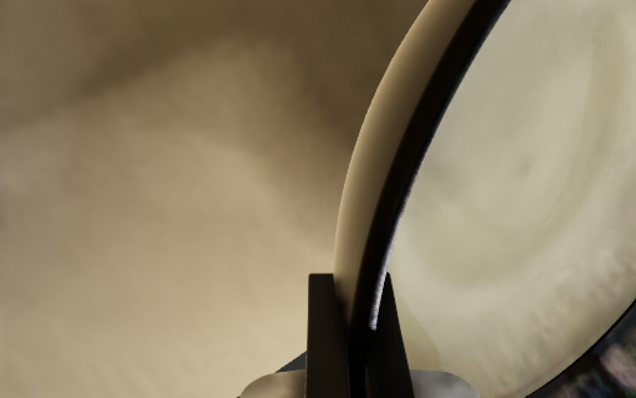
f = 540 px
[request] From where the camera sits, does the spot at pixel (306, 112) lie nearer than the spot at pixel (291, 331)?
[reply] Yes.
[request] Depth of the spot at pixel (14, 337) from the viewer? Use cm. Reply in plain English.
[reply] Estimated at 18.0 cm.
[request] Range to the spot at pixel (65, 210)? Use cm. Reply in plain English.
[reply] 17.0 cm, roughly.
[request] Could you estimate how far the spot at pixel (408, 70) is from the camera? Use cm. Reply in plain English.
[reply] It's roughly 9.2 cm from the lens.
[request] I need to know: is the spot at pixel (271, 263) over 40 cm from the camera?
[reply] No.
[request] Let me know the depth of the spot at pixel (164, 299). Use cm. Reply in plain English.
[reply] Maybe 20.4 cm.
